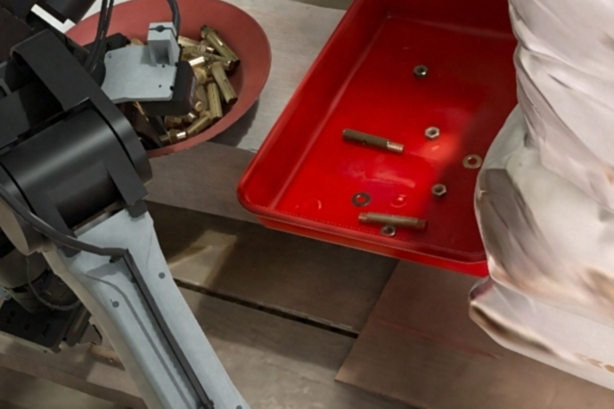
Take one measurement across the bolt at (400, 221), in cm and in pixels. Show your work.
Actual size ≈ 6.1 cm
Edge pixels: (358, 216), (427, 225)
Size in pixels = √((427 − 358)² + (225 − 216)²) = 70 px
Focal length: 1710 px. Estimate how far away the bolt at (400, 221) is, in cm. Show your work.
Depth = focal length × actual size / size in pixels = 1710 × 6.1 / 70 = 149.0 cm
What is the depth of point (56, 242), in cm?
103.0
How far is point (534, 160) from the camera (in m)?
1.265
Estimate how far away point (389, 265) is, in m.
1.559
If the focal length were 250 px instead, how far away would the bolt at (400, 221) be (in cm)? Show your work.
Depth = focal length × actual size / size in pixels = 250 × 6.1 / 70 = 21.8 cm
